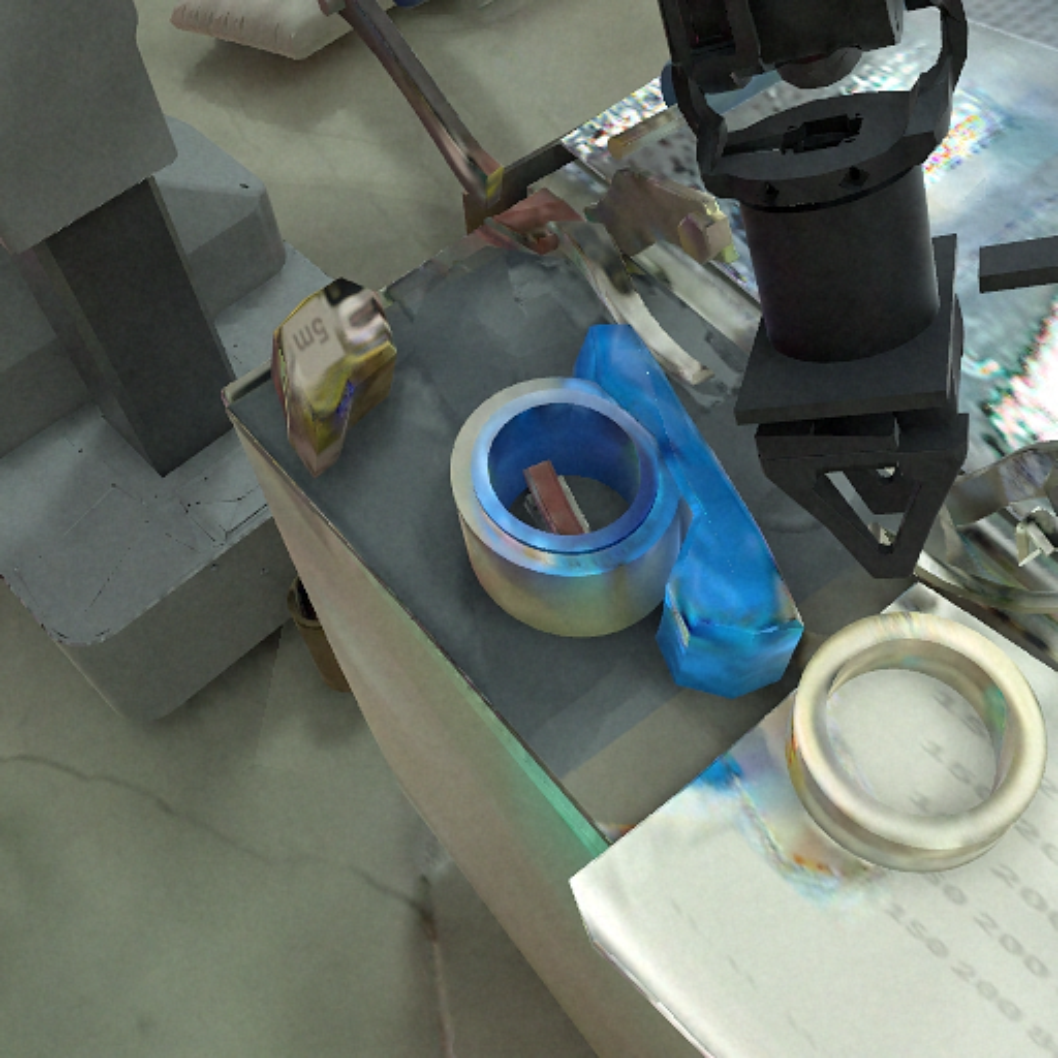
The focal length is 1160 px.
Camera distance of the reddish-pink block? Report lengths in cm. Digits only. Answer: 53.6
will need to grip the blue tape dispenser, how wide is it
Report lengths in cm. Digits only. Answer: 11.4
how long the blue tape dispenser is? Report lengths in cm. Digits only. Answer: 16.4
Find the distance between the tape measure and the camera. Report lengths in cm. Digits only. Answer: 57.0
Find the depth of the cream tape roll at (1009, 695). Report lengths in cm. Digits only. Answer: 45.8
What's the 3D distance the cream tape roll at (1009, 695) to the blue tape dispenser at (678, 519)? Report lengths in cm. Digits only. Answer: 15.1
